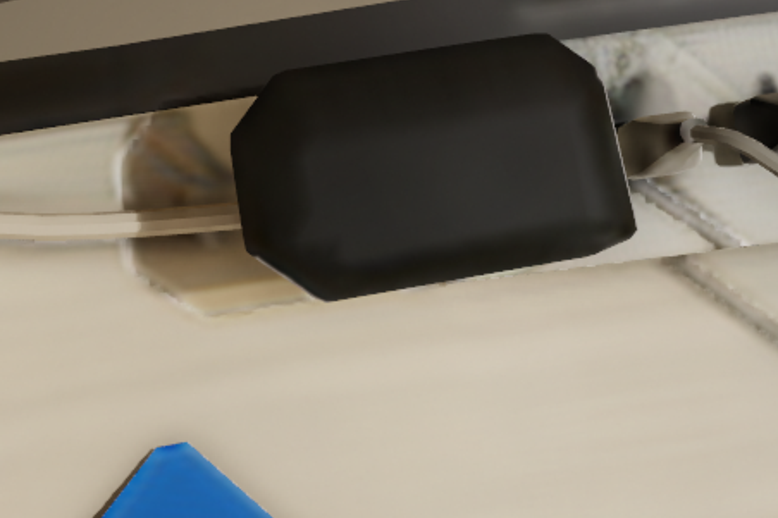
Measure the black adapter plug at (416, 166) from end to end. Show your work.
True span ≈ 9.6 cm
Edges: (237, 198), (615, 131)
Span in the image = √((615 - 237)² + (198 - 131)²) = 384 px
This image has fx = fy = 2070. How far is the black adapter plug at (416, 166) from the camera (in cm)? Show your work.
Depth = focal length · true span / span in the image = 2070 · 9.6 / 384 = 51.8 cm
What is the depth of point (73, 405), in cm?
57.2
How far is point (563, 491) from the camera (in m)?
0.571
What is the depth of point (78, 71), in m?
0.580
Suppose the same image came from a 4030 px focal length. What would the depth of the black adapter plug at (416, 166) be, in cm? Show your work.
Depth = focal length · true span / span in the image = 4030 · 9.6 / 384 = 100.8 cm
